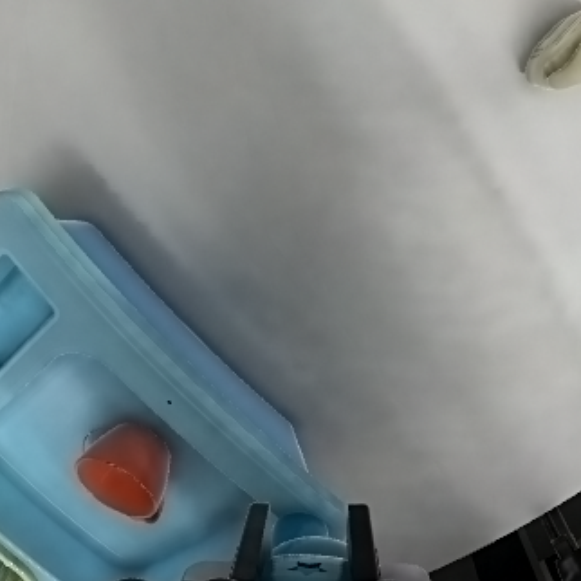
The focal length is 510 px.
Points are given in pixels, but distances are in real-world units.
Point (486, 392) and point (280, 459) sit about 16.8 cm from each other.
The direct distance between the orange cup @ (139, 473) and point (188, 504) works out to 7.8 cm.
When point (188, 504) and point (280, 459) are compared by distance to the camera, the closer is point (280, 459).
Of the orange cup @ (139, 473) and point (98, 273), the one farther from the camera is the orange cup @ (139, 473).
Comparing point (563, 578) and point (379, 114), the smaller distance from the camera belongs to point (379, 114).
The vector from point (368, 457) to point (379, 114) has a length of 25.0 cm.
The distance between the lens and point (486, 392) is 35.4 cm.
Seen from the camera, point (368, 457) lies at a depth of 37.9 cm.
